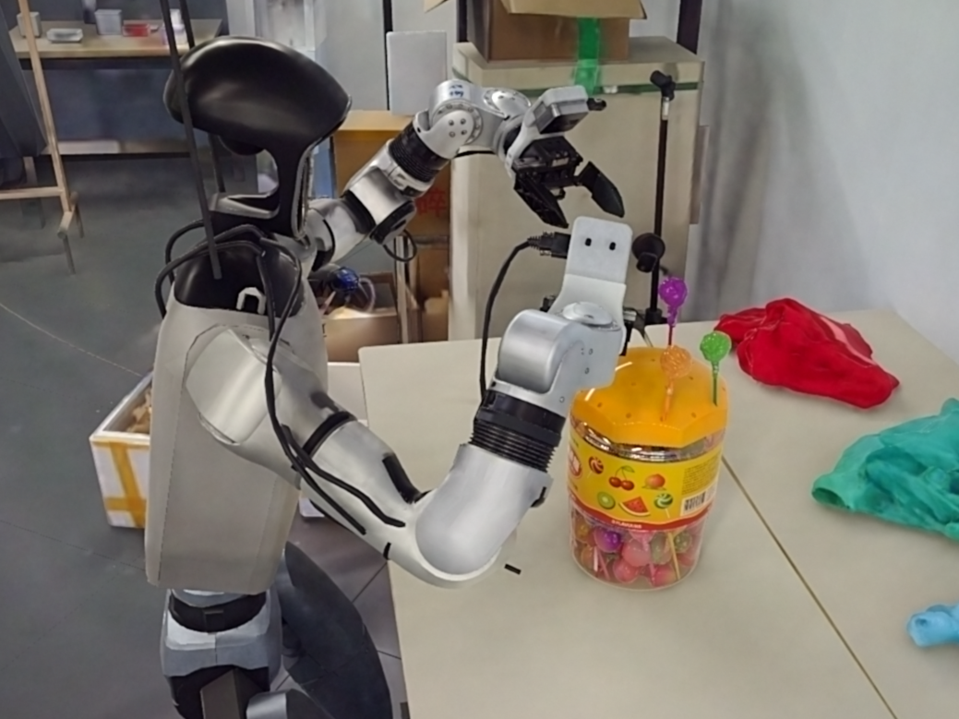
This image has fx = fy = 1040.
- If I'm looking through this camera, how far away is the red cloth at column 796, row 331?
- About 1.368 meters.
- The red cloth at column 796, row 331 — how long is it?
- About 0.268 meters.
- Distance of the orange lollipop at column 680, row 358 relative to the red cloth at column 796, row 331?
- About 0.547 meters.
